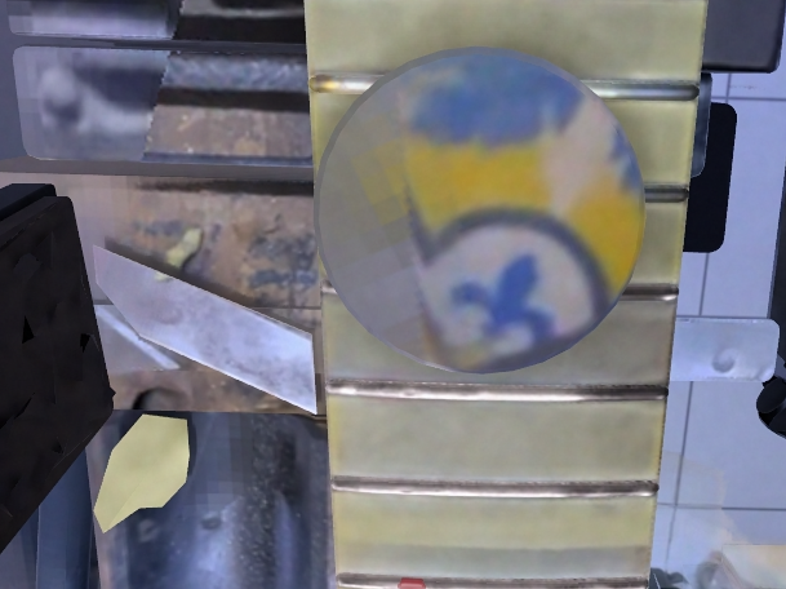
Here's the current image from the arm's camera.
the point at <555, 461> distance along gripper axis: 30 mm
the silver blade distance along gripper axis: 84 mm
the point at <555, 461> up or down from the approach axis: Down
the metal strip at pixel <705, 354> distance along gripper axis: 87 mm
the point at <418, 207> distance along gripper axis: 24 mm
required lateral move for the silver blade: Left
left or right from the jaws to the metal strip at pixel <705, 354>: Right
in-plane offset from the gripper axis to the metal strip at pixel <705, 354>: 52 mm right; 53 mm down
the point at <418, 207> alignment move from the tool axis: 8 mm left; 4 mm up
